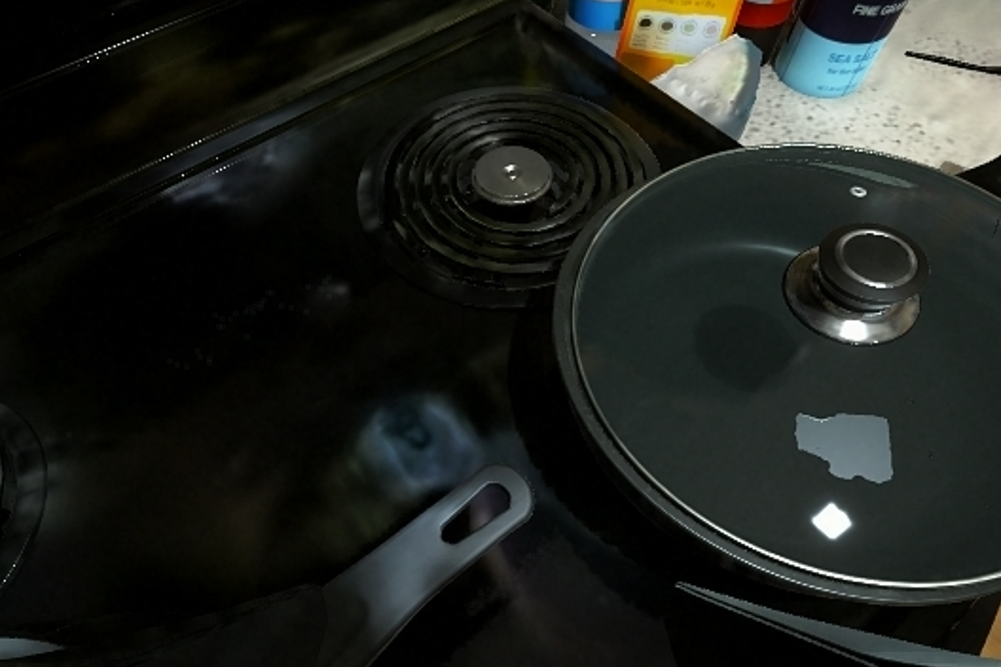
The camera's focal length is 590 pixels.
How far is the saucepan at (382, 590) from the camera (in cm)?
22.7
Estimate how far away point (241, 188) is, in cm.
46.0
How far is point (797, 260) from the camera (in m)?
0.293
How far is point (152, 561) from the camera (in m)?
0.326
